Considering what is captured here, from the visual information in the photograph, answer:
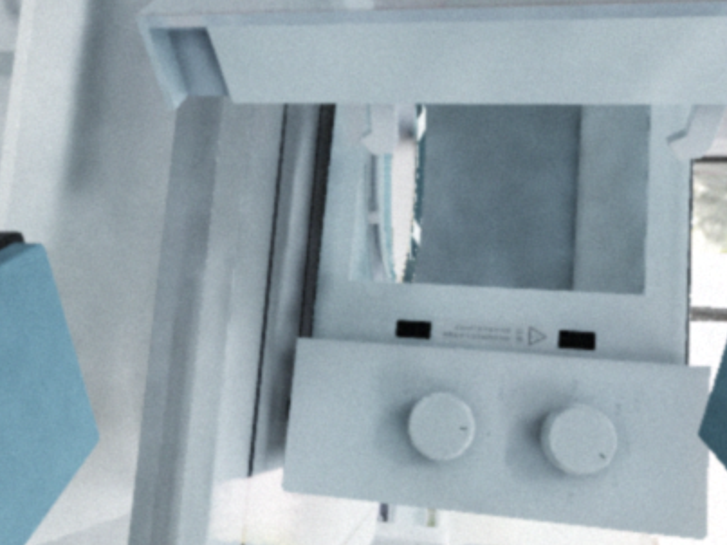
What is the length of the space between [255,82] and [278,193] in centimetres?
17.3

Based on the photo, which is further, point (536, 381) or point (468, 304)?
point (468, 304)

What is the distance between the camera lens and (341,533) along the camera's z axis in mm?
590

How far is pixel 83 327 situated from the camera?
1.650 ft

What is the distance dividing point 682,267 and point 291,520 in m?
0.32

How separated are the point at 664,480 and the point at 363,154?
11.09 inches

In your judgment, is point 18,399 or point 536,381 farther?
point 536,381

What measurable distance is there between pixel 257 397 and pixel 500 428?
5.74 inches

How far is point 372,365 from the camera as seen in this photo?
34.0 centimetres

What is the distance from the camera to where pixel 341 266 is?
39.2cm

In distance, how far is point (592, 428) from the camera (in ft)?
0.96

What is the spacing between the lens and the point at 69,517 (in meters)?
0.48

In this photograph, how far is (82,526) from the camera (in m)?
0.50

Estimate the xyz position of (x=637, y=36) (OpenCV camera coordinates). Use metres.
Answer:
(0.076, -0.063, 0.164)

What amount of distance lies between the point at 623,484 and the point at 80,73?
1.680ft

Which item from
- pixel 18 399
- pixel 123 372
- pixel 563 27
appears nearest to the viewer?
pixel 18 399

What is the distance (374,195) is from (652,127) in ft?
0.67

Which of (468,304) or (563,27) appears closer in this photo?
(563,27)

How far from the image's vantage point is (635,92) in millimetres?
175

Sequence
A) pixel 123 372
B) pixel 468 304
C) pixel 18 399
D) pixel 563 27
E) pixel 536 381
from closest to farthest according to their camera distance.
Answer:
1. pixel 18 399
2. pixel 563 27
3. pixel 536 381
4. pixel 468 304
5. pixel 123 372

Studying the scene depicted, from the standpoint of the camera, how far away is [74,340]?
19.35 inches

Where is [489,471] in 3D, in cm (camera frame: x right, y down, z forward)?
(7.3, 11.5, 31.2)

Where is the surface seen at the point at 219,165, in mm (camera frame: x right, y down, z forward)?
(-77, -55, 319)
